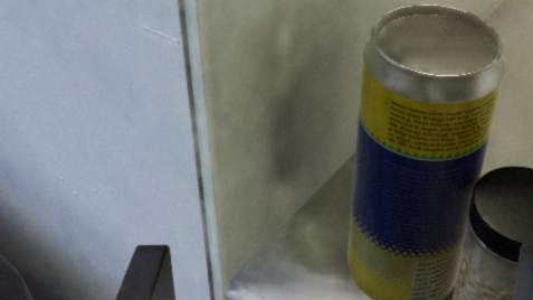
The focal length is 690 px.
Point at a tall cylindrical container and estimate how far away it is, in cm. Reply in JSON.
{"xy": [439, 143], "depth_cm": 27.0}
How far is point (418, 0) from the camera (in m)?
0.429
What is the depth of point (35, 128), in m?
0.392
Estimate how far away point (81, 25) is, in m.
0.308
